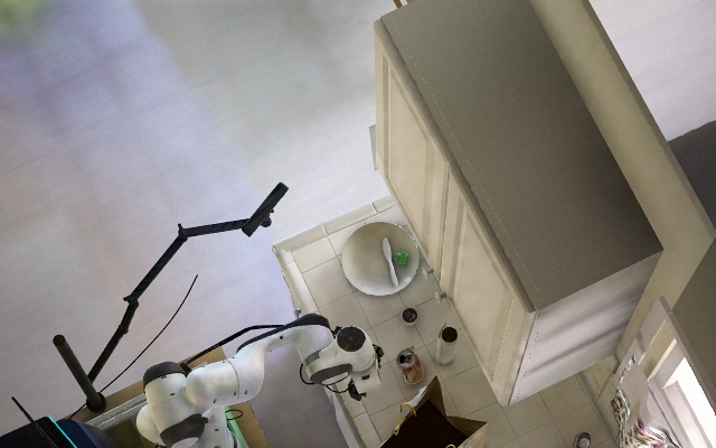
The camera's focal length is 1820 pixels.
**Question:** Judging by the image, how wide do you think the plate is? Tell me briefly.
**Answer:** roughly 0.22 metres

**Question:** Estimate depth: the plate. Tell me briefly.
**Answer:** 5.09 metres.

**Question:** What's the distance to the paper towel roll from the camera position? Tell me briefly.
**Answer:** 4.85 metres from the camera.

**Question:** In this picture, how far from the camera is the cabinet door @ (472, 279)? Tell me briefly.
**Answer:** It's roughly 4.06 metres from the lens.

